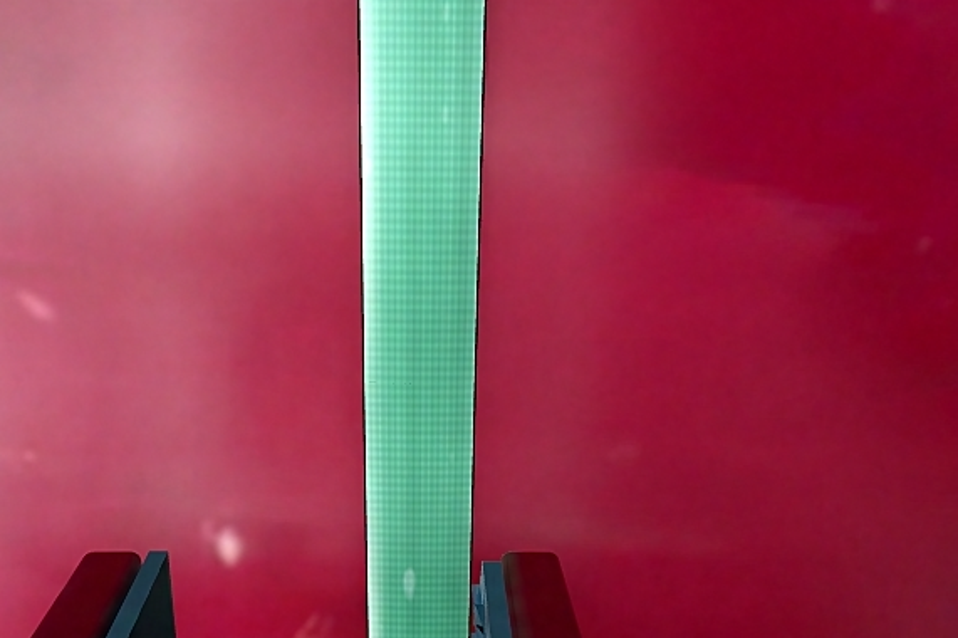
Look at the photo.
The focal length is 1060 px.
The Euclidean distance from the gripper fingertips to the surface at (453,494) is 42 mm.
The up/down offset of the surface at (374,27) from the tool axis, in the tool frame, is 61 mm up.
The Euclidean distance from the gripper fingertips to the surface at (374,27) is 72 mm.
